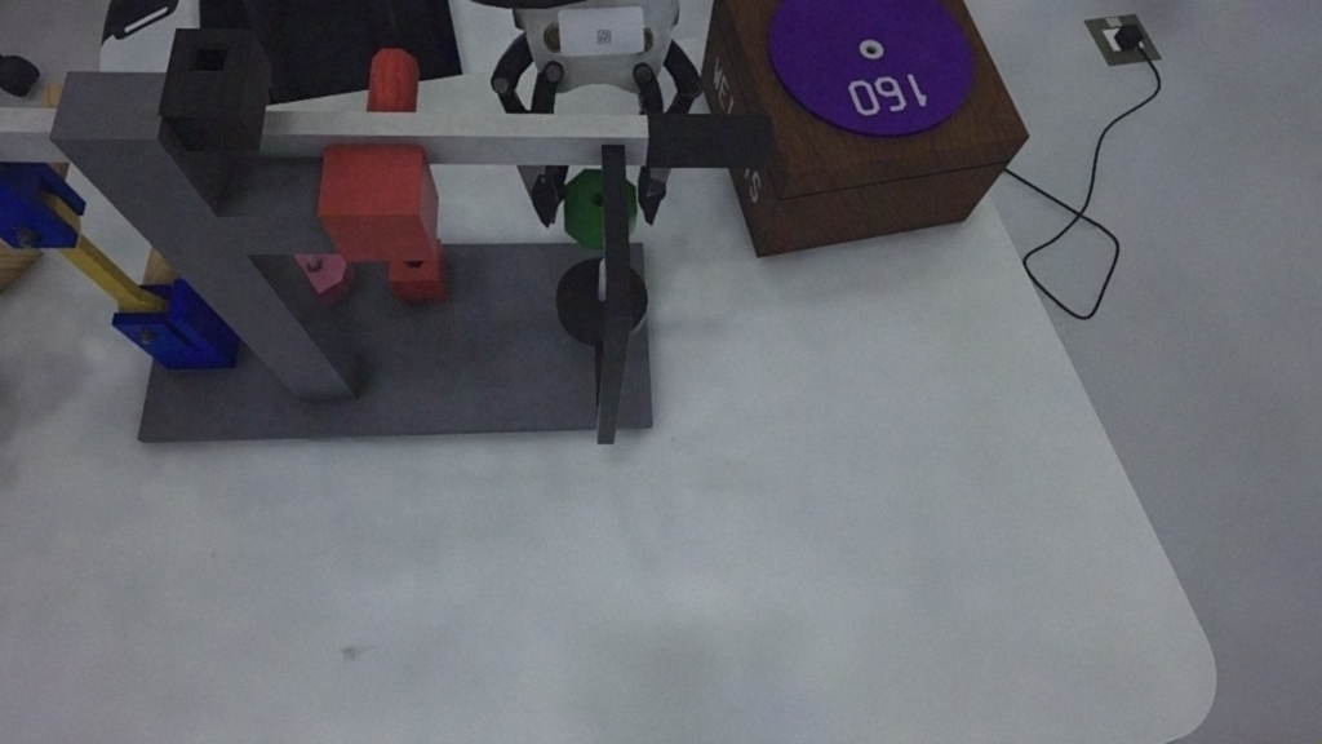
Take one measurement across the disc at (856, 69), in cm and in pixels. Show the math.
Physical size: about 13.7 cm
Endpoints: (773, 69), (973, 69)
Size in pixels = 973 - 773 = 200 px
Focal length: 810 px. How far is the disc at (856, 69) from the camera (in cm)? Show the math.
Depth = focal length * physical size / size in pixels = 810 * 13.7 / 200 = 55.5 cm
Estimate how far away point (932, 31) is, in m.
0.559
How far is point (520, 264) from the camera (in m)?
0.579
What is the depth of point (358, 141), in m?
0.340
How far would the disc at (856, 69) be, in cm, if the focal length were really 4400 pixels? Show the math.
Depth = focal length * physical size / size in pixels = 4400 * 13.7 / 200 = 301.4 cm
